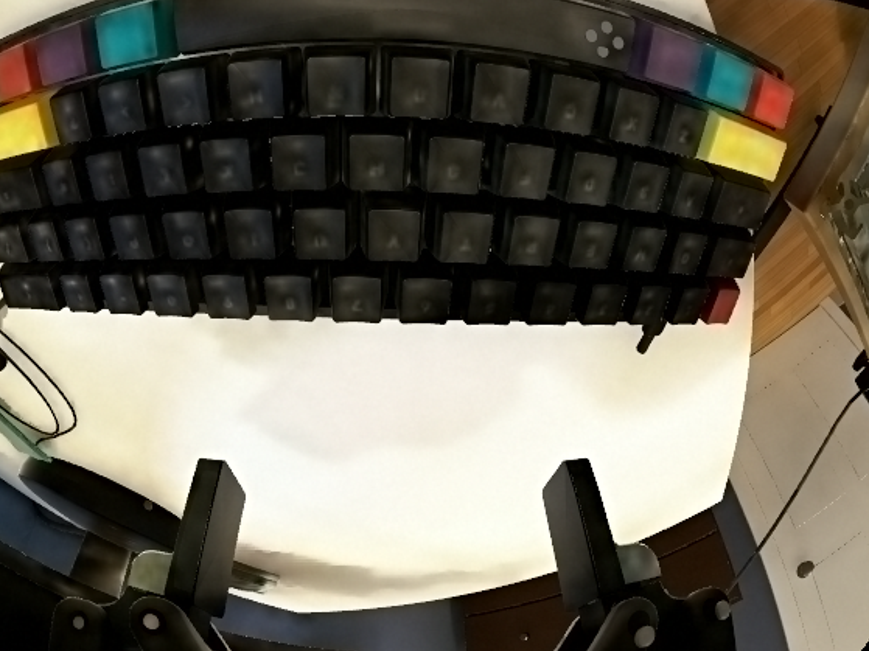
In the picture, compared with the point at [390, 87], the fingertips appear lower.
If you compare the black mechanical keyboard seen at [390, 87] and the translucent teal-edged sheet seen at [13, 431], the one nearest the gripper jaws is the black mechanical keyboard.
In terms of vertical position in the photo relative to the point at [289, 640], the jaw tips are further up.
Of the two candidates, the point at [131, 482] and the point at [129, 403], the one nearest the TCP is the point at [129, 403].
